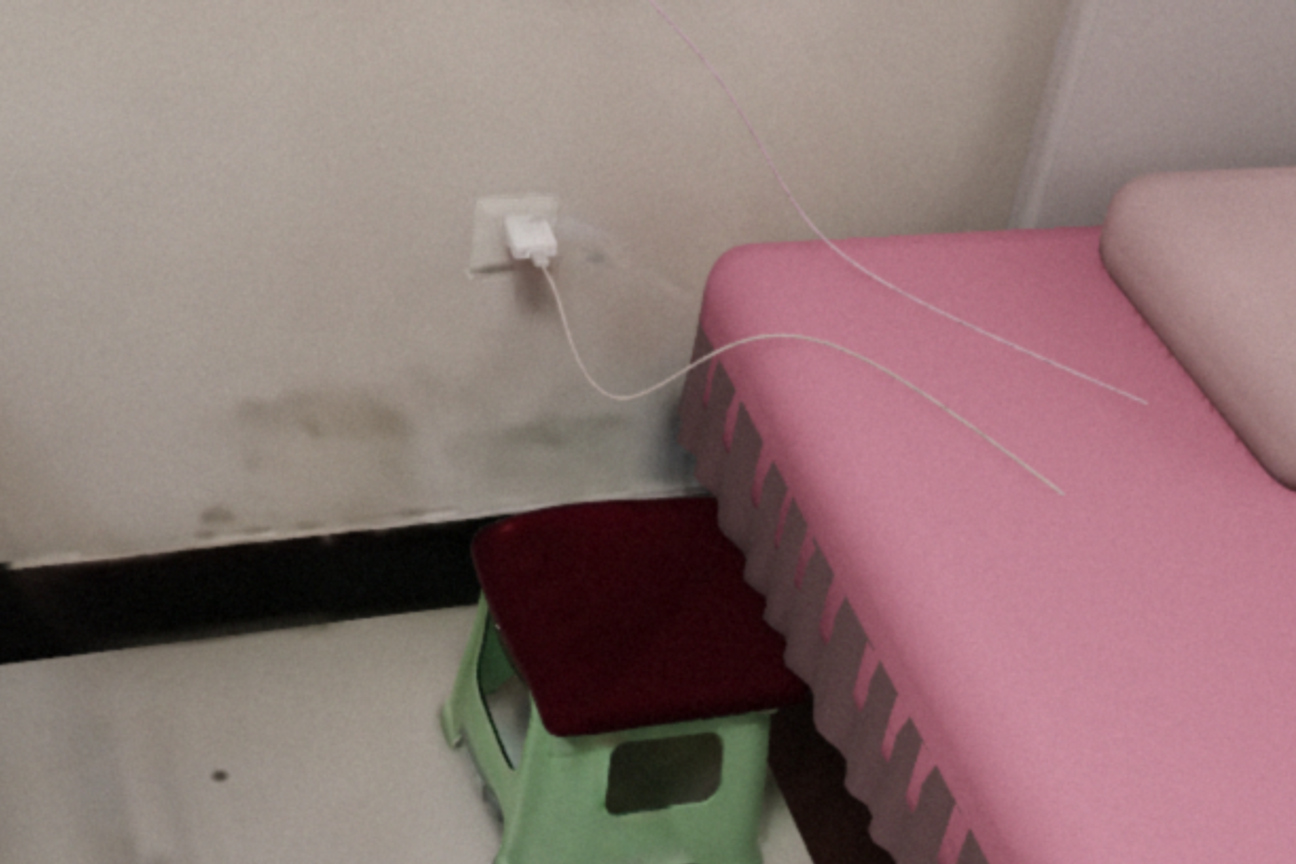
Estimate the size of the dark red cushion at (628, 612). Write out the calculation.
True span ≈ 26.1 cm
Opposite edges: (499, 631), (761, 593)
Span in pixels = √((761 − 499)² + (631 − 593)²) = 265 px
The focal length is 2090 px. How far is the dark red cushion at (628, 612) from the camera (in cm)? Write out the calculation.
Distance = focal length × true span / span in pixels = 2090 × 26.1 / 265 = 205.8 cm
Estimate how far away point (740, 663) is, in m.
1.970
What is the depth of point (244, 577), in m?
2.236
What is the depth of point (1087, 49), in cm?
211.0
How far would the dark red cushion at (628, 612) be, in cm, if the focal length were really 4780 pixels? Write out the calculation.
Distance = focal length × true span / span in pixels = 4780 × 26.1 / 265 = 470.8 cm
